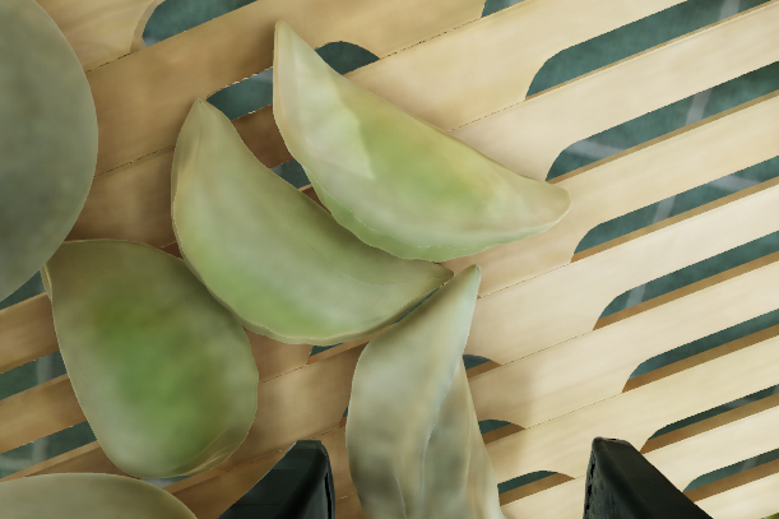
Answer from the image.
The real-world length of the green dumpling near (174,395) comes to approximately 1.6 inches.
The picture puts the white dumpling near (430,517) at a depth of 4.0 inches.
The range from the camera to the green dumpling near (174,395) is 4.3 inches.
